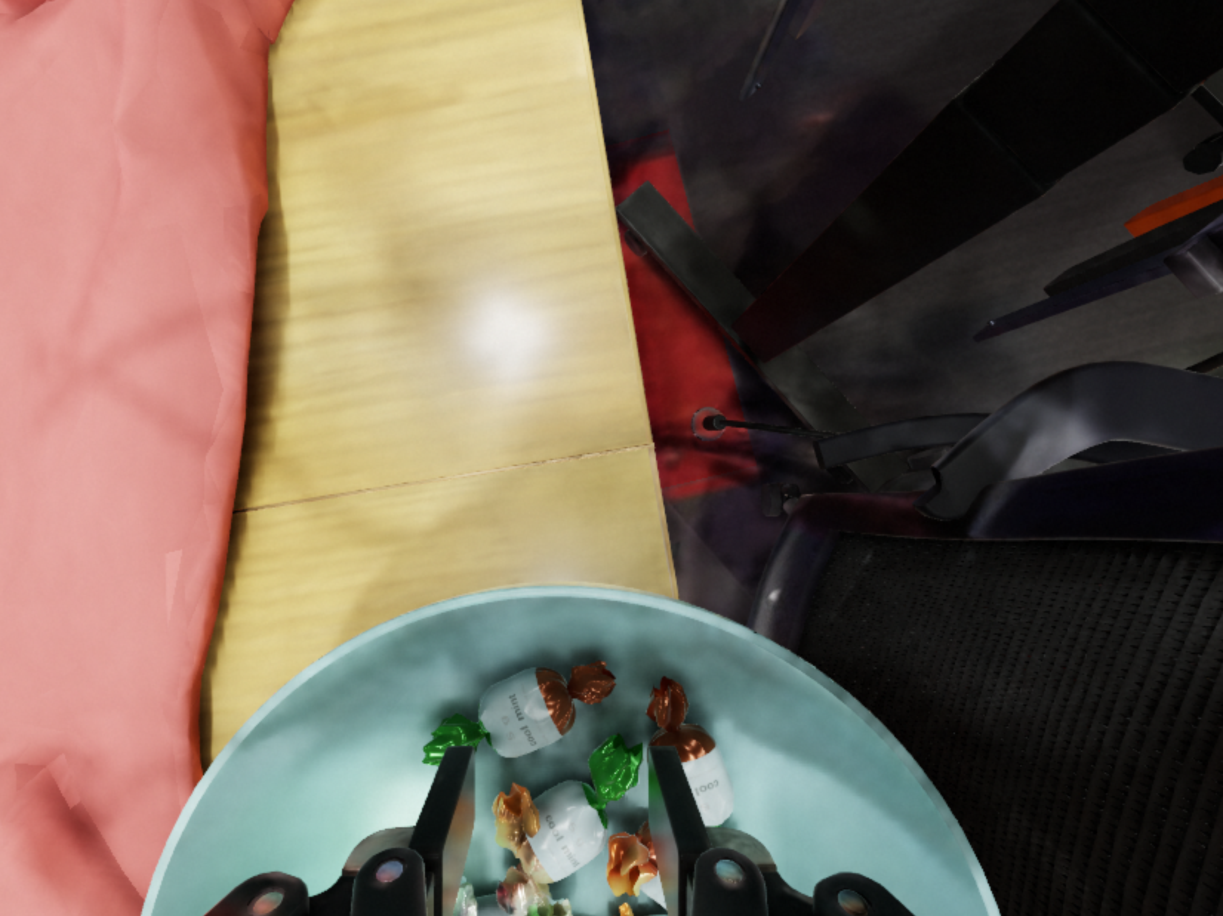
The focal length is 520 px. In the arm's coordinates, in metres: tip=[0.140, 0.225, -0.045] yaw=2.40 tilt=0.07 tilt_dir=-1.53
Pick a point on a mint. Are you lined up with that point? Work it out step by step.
Mint: at (520, 702)
Where the gripper would land: (565, 728)
Offset right in the picture ≈ -0.013 m
Offset up in the picture ≈ 0.013 m
Picture right, in the arm's axes = (cos(yaw), sin(yaw)) = (cos(2.40), sin(2.40)) = (-0.737, 0.675)
Picture up, in the arm's axes = (-sin(yaw), cos(yaw)) = (-0.675, -0.737)
Move = offset right * picture right + offset up * picture up = -0.013 * (-0.737, 0.675) + 0.013 * (-0.675, -0.737) = (0.001, -0.018) m
Goal = tip + move = (0.140, 0.225) + (0.001, -0.018) = (0.141, 0.207) m
Length of the move = sqrt(0.001^2 + (-0.018)^2) = 0.018 m
Lined up (within 0.02 m)? 0.018 < 0.02, so yes
